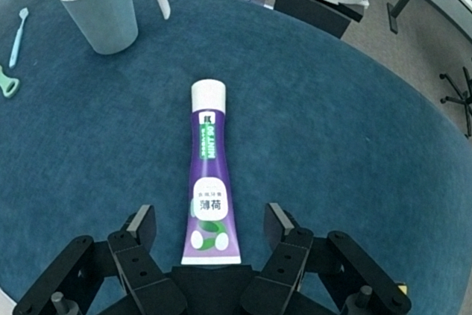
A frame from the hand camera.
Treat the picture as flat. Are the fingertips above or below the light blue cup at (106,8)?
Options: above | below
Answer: below
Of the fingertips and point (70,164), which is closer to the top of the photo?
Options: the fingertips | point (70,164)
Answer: point (70,164)
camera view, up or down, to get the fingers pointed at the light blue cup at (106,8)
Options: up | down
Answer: up
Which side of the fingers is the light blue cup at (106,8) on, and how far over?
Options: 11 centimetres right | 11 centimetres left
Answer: 11 centimetres left
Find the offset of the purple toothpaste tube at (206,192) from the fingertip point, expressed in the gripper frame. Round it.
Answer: 0 centimetres left, 0 centimetres up, 4 centimetres forward
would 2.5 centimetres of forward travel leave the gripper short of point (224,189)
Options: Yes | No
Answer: Yes
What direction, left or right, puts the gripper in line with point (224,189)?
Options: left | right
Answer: right
